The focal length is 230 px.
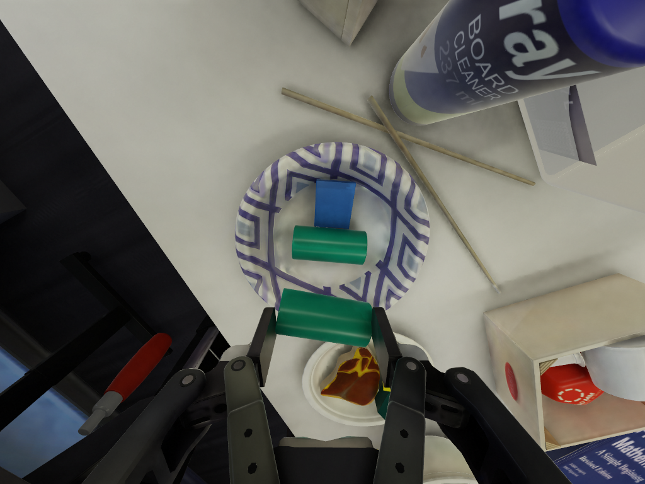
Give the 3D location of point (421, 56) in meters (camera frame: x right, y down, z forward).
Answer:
(0.049, -0.092, 0.114)

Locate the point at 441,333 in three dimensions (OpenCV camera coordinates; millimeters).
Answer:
(131, 100, 253)

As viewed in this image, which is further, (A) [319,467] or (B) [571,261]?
(B) [571,261]

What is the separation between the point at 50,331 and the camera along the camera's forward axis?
1188 mm

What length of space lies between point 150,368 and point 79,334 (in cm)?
98.9

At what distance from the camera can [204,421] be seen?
0.093 m

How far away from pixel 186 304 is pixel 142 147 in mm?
1148

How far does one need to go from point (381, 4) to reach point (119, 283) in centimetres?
141.4

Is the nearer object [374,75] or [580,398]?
[374,75]

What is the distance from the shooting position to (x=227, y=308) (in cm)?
24.0

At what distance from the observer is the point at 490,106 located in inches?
4.06

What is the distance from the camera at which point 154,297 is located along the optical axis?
111.6cm

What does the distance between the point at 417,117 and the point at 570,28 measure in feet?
0.344

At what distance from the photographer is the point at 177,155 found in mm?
187

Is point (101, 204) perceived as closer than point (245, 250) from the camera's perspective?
No

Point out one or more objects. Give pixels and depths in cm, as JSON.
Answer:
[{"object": "green block", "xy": [351, 328], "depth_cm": 14.2}, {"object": "small blue block", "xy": [337, 203], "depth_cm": 18.0}, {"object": "wooden skewer", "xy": [422, 178], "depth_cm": 18.6}]

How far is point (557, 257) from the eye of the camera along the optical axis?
0.723 ft

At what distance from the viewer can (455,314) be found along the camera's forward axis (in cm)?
24.4
